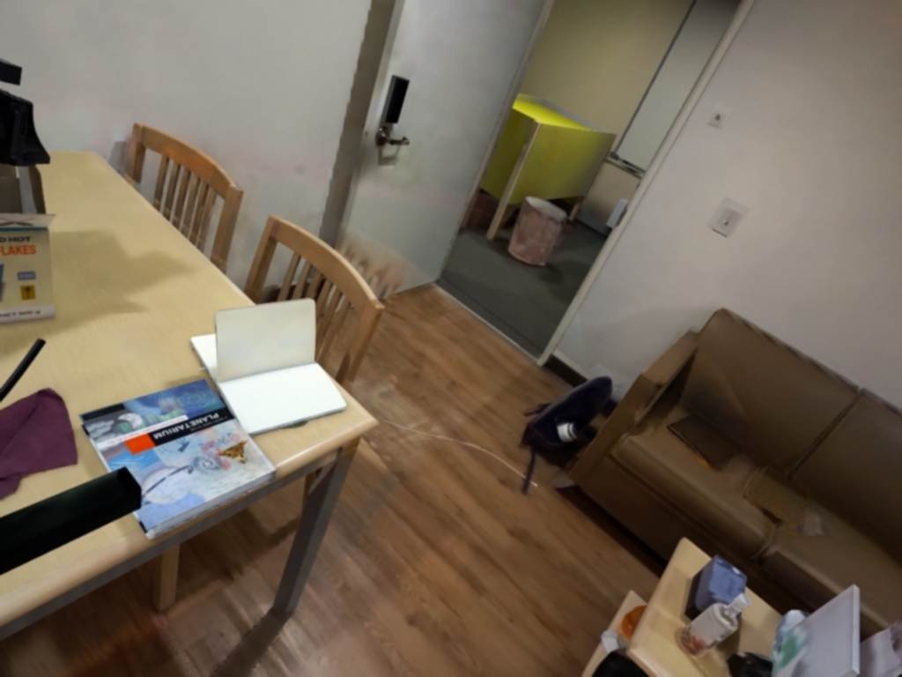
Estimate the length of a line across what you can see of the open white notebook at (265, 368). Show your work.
Real size ≈ 24.1 cm
Opposite edges: (247, 306), (284, 428)
Apparent size = √((284 − 247)² + (428 − 306)²) = 127 px
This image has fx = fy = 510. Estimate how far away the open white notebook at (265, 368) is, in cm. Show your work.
Distance = focal length × real size ÷ apparent size = 510 × 24.1 ÷ 127 = 96.8 cm
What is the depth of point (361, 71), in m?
2.153
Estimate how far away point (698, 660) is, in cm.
124.1
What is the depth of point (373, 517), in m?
1.758
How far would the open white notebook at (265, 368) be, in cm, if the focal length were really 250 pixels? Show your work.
Distance = focal length × real size ÷ apparent size = 250 × 24.1 ÷ 127 = 47.4 cm
